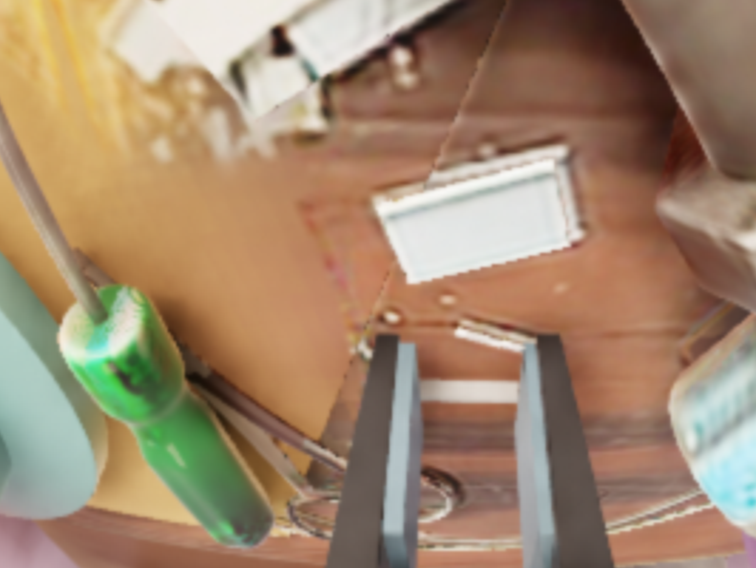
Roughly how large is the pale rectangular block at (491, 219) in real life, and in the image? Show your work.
Physical size ≈ 2.6 cm
Endpoints: (392, 244), (559, 203)
Size in the image = √((559 − 392)² + (244 − 203)²) = 172 px
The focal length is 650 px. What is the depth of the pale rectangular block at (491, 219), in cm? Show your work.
Distance = focal length × physical size / size in the image = 650 × 2.6 / 172 = 9.8 cm
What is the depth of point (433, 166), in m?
0.094
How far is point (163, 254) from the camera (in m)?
0.104
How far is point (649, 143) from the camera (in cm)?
9.4
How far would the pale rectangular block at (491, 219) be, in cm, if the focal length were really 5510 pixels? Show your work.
Distance = focal length × physical size / size in the image = 5510 × 2.6 / 172 = 83.3 cm
